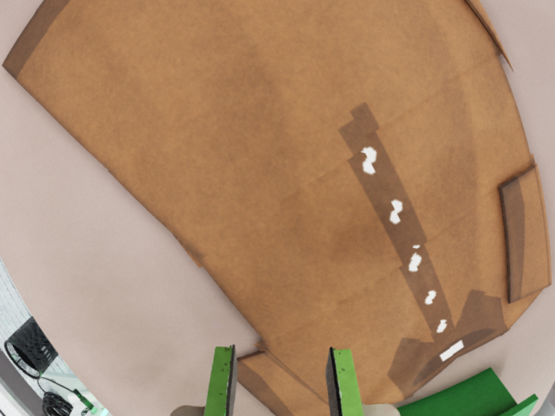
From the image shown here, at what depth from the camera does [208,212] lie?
16.4 centimetres

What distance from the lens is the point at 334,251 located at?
171mm

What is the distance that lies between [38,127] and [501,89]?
0.322 m

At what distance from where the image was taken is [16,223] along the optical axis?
6.89 inches

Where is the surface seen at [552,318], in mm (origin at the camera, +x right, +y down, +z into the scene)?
(312, 135, 207)

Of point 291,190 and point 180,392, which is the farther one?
point 180,392

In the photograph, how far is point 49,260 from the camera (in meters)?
0.184

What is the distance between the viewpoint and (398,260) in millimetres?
173

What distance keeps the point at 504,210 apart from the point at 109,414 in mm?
635

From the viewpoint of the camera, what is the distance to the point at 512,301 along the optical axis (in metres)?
0.183

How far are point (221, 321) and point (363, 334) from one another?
0.338 ft

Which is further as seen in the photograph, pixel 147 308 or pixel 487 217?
pixel 147 308

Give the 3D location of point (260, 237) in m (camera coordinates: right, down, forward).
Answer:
(-0.010, 0.017, 0.168)

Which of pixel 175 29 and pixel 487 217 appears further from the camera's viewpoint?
pixel 487 217

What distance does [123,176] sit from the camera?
15.8cm

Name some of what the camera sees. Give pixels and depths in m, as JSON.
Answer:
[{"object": "mesh pen cup", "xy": [40, 352], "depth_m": 0.313}]

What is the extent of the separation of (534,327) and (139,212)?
39.0 centimetres

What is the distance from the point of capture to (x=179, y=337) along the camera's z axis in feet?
0.655
